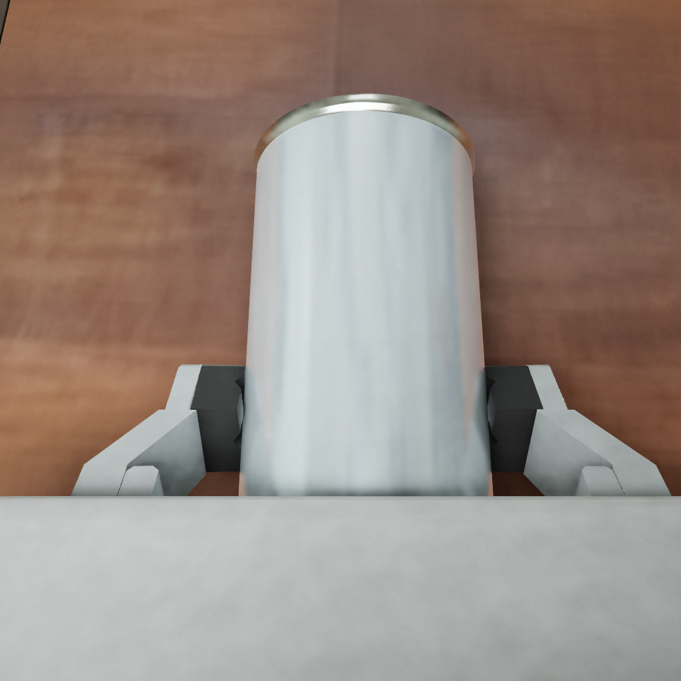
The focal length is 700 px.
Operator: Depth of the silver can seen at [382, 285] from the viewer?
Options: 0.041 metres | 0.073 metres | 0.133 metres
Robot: 0.133 metres
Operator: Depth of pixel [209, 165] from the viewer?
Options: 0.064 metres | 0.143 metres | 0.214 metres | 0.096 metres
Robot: 0.214 metres
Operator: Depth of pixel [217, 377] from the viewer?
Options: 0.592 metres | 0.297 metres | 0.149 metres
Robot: 0.149 metres
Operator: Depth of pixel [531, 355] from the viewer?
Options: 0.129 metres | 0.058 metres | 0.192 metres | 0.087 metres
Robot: 0.192 metres
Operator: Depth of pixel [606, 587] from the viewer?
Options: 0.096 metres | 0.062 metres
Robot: 0.096 metres
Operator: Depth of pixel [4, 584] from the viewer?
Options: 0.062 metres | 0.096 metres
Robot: 0.096 metres
